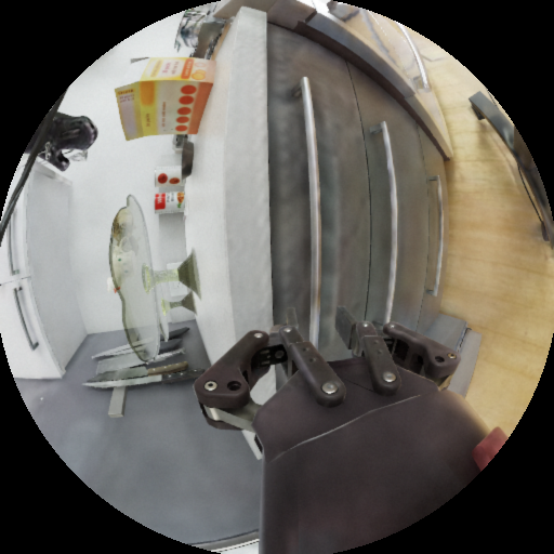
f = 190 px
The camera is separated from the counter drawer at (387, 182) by 0.261m.
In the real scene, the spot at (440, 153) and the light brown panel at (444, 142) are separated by 0.110m, point to point.
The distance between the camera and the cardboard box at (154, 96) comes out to 0.147m.
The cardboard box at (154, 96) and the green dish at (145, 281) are 0.301m apart.
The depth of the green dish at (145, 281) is 0.287m.
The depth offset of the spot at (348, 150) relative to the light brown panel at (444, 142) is -0.165m.
